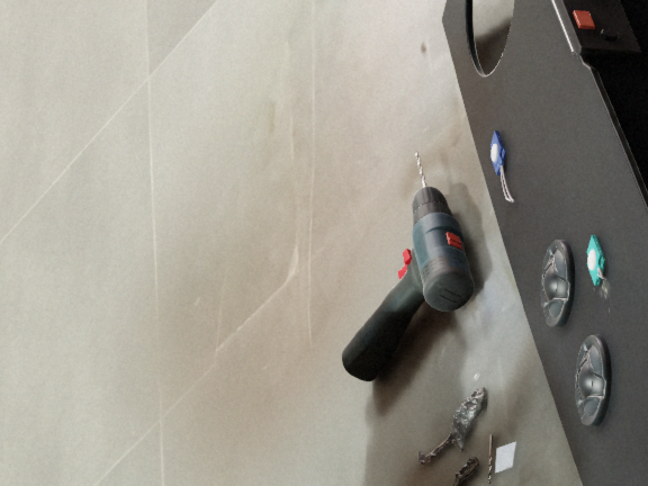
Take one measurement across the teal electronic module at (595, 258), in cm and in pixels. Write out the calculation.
True size: about 4.9 cm
Opposite edges: (594, 235), (597, 285)
Size in the image = sqrt((597 - 594)^2 + (285 - 235)^2) = 50 px
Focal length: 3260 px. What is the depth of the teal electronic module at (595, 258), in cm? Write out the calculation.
Depth = focal length * true size / size in the image = 3260 * 4.9 / 50 = 319.5 cm
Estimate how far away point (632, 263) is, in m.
2.95
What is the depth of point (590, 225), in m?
3.07
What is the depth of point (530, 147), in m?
3.27
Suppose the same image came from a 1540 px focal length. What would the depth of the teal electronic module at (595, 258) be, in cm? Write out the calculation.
Depth = focal length * true size / size in the image = 1540 * 4.9 / 50 = 150.9 cm
